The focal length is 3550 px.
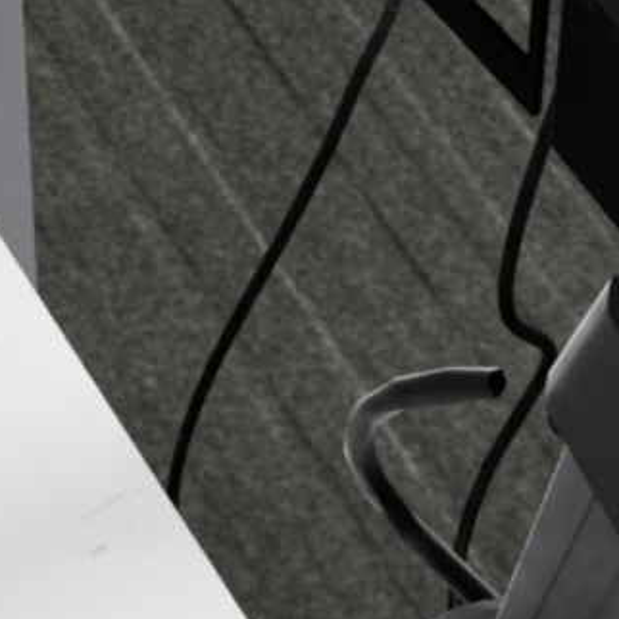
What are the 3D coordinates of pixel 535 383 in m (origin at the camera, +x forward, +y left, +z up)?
(1.193, -0.076, -0.025)

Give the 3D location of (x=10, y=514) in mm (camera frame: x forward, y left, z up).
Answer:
(906, 76, -52)

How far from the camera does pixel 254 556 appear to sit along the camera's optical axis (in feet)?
5.945

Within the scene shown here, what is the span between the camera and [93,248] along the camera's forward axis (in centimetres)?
194.8

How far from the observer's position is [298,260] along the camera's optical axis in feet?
6.376

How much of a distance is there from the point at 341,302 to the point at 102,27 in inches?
9.85

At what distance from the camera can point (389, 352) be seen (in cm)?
190.1

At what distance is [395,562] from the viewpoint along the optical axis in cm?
181.0

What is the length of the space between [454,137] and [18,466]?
1.109m

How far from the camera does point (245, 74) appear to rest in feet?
6.680

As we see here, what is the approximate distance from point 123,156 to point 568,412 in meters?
1.492

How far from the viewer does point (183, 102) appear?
202.1 centimetres

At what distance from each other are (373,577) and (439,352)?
6.05 inches

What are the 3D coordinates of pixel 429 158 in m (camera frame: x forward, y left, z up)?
(1.994, -0.067, 0.085)

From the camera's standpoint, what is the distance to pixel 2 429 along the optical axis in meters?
0.924

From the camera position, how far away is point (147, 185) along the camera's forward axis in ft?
6.492
